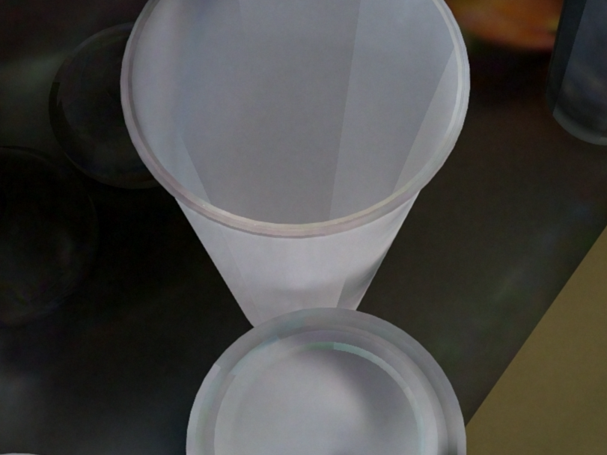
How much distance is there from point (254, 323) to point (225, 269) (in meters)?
0.113

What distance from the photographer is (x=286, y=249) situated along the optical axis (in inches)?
12.09

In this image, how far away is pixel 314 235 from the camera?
28.2cm

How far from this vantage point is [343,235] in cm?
29.9

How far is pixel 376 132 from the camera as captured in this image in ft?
1.310

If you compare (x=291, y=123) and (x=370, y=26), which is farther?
(x=291, y=123)

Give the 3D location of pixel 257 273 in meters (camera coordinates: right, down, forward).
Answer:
(-0.016, 0.015, 0.350)

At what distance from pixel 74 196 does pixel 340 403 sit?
8.74 inches

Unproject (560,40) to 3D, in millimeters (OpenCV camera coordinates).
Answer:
(121, -88, 487)

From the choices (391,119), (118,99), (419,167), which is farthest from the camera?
(118,99)

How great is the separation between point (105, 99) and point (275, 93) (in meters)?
0.148

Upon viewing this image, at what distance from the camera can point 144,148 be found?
0.292 m

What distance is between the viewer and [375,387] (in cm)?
34.3

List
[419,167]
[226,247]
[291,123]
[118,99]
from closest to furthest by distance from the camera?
[226,247] → [419,167] → [291,123] → [118,99]

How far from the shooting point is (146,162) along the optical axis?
291mm

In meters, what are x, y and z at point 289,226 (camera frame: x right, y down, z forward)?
(-0.004, 0.000, 0.283)

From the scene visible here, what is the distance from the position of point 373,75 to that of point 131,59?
0.331 ft

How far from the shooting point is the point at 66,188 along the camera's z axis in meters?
0.506

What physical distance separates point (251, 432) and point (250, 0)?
0.141 meters

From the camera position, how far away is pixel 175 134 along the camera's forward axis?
1.174 feet

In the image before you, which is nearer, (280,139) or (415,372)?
(415,372)

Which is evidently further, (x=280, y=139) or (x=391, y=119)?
(x=280, y=139)
